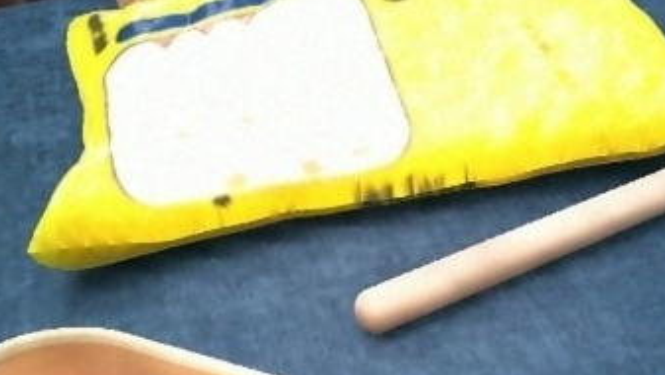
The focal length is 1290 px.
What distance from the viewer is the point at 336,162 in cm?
47.6

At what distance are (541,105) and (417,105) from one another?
46 millimetres

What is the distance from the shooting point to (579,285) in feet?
1.41

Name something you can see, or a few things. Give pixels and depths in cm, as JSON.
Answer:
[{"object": "yellow snack bag", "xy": [478, 66], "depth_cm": 50.0}]

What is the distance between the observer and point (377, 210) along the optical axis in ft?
1.61

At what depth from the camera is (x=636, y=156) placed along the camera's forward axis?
47.8cm

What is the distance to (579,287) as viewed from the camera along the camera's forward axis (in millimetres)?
429

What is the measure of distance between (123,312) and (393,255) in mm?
98

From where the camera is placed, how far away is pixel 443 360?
0.41 metres

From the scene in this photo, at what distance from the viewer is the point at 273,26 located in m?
0.53

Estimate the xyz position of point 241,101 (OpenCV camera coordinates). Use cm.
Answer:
(-3.5, -3.3, 50.1)

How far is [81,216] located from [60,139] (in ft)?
0.44

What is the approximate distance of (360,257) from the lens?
1.520 ft

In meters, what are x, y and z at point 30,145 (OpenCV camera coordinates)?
(-0.134, -0.019, 0.579)

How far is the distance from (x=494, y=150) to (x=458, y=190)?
2.6 cm
